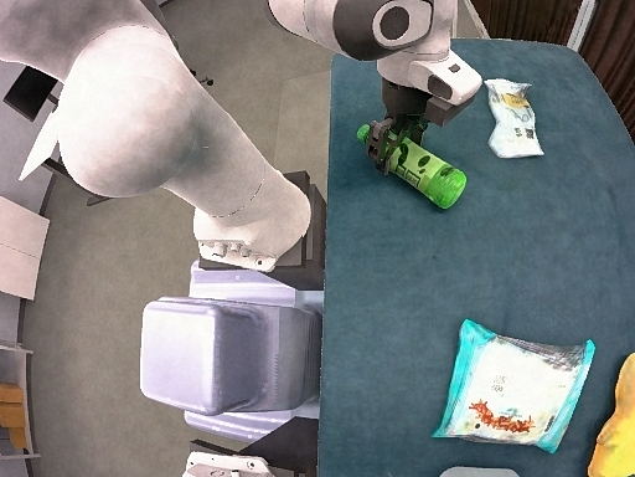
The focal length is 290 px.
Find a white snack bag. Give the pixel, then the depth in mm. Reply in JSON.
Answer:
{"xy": [520, 117], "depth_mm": 419}

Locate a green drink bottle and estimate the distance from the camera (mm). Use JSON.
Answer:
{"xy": [429, 174], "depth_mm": 394}

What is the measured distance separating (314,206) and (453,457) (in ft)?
1.54

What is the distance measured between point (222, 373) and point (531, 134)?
2.282 ft

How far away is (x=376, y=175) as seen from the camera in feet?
1.59

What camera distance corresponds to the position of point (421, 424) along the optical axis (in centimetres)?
33.7

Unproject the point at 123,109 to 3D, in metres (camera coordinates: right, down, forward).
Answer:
(-0.104, -0.069, 0.121)

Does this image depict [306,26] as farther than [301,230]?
No

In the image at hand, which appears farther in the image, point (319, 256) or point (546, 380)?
point (319, 256)

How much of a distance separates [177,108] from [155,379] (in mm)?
508

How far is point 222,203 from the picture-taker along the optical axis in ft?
1.05

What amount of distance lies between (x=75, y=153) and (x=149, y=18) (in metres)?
0.17

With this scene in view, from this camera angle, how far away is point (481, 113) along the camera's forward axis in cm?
46.3

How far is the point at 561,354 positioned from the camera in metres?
0.28

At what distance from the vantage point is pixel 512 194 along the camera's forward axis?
1.318 feet

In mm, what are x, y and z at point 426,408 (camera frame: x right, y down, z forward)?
(155, 241, 344)

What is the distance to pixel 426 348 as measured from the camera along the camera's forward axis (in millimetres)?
373

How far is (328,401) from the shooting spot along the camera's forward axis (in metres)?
0.39
